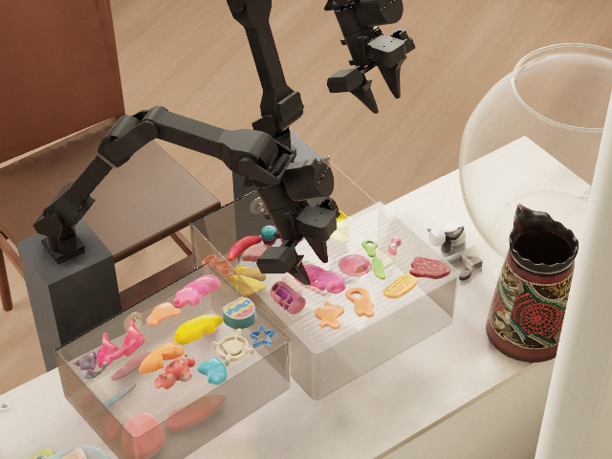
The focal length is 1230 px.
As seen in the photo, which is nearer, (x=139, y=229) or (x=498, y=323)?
(x=498, y=323)

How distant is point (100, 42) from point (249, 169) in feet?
3.098

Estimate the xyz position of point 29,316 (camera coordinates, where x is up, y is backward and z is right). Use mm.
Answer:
(-224, -3135, -709)

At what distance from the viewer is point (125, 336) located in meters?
2.041

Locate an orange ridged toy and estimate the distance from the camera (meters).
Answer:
[157, 357], 2.008 meters

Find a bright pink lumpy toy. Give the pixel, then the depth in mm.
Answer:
(338, 283), 2126 mm

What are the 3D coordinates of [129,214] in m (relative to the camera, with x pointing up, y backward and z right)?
(0.033, -2.738, -0.394)

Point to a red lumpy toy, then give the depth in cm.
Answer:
(180,370), 198.4 cm

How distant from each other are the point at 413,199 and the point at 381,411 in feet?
1.787

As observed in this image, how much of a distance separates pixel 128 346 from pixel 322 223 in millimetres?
381

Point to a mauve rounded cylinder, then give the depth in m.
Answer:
(284, 299), 2.083 m

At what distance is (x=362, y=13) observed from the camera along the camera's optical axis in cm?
214.7

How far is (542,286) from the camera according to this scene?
2.063 metres

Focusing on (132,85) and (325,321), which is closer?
(325,321)

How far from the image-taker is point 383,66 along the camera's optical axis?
2.277m

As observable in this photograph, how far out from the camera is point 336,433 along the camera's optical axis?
6.788 feet

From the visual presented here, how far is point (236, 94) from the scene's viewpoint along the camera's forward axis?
3.799m

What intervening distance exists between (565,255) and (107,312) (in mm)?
923

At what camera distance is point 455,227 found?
7.810ft

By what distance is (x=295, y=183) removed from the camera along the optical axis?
2000 millimetres

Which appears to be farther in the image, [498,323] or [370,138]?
[370,138]
